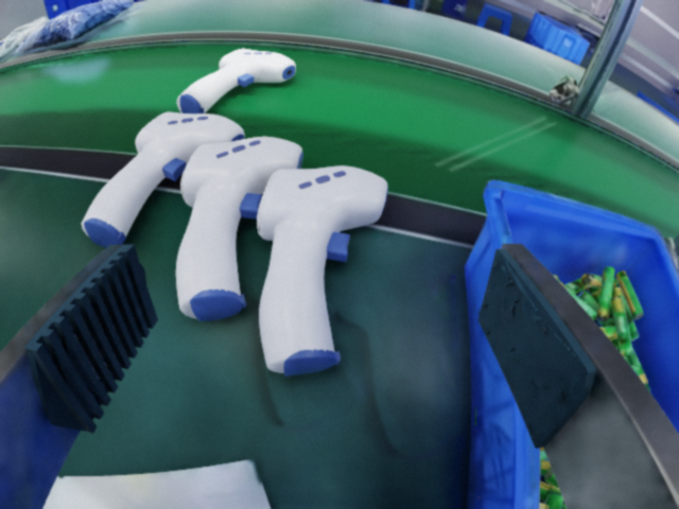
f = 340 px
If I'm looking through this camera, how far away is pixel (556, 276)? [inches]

Roughly 9 in.

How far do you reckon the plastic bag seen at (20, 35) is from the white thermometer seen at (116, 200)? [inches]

39 in or so.

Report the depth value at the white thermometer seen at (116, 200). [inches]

Somewhere near 8 in.

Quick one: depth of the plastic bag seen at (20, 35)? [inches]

Maybe 20 in.

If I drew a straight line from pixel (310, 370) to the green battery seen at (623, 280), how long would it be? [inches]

roughly 10 in

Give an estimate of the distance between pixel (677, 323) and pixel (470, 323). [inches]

The distance is about 6 in.

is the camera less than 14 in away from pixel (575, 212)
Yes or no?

yes

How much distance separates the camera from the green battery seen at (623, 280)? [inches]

Maybe 8 in.

